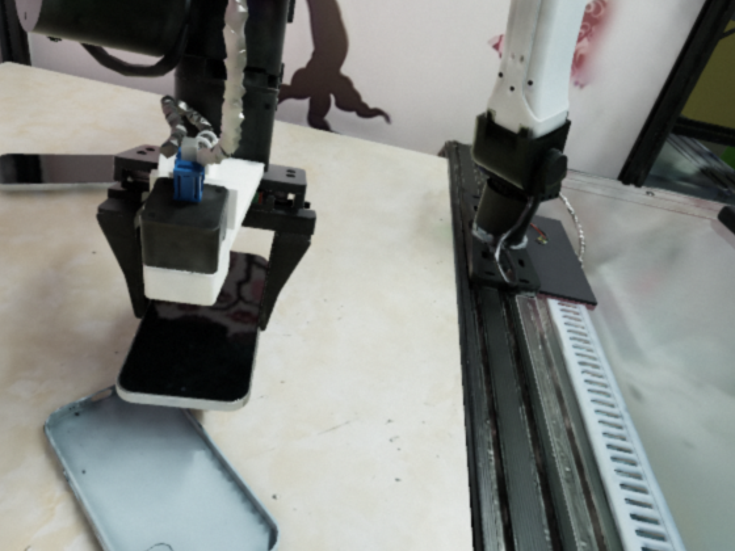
the black phone at (21, 172) z distance from camera (inches) ... 20.8
distance camera to the grey-blue phone case at (133, 504) (inches) ... 11.4
viewer distance to the spot at (152, 531) (inches) ... 11.0
further back: the spot at (33, 74) or the spot at (261, 358) ... spot at (33, 74)
camera range to the spot at (416, 255) (inches) ... 22.4
lens-to-spot at (461, 230) distance (inches) ... 24.9
the spot at (456, 348)/the spot at (484, 505) closer to camera ... spot at (484, 505)
